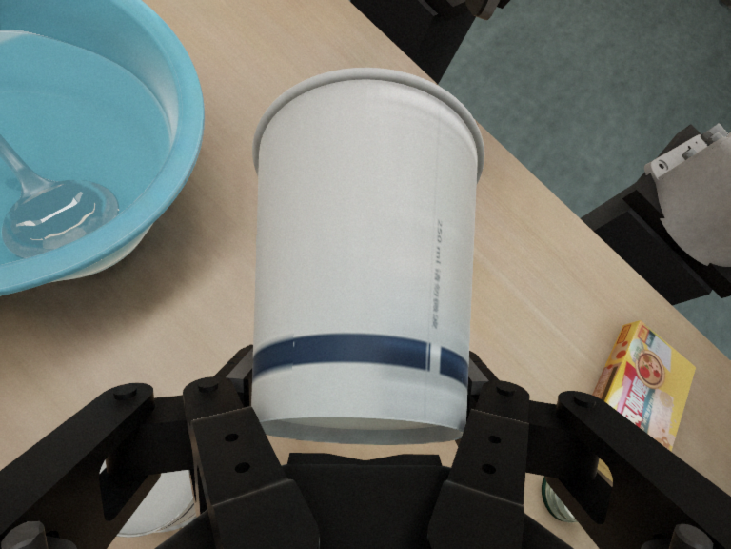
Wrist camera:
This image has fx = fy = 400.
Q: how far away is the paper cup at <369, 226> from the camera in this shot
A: About 9.4 centimetres.
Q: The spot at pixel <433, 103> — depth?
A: About 11.3 centimetres.
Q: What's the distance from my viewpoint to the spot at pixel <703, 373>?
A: About 44.2 centimetres.
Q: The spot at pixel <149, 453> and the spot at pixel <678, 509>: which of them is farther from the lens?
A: The spot at pixel <149, 453>.
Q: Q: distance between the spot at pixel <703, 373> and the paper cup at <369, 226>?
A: About 52.3 centimetres.
